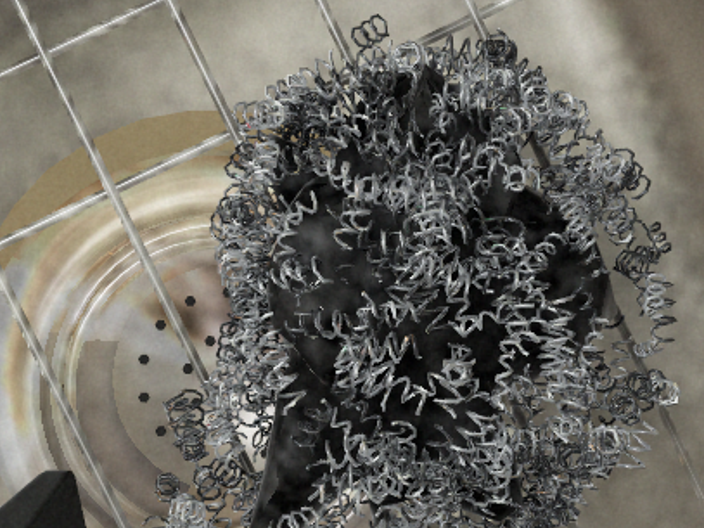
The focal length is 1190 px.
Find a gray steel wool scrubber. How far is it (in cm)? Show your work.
Location: (422, 350)
Endpoints: (230, 322), (644, 421)
Apparent span = √((644 − 230)² + (421 − 322)²) = 426 px
Physical span ≈ 6.8 cm
Depth = focal length × physical span ÷ apparent span = 1190 × 6.8 ÷ 426 = 19.0 cm
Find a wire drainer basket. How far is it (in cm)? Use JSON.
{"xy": [45, 57], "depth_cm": 21.1}
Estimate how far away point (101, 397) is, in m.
0.288
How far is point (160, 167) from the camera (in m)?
0.215
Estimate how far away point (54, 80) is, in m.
0.211
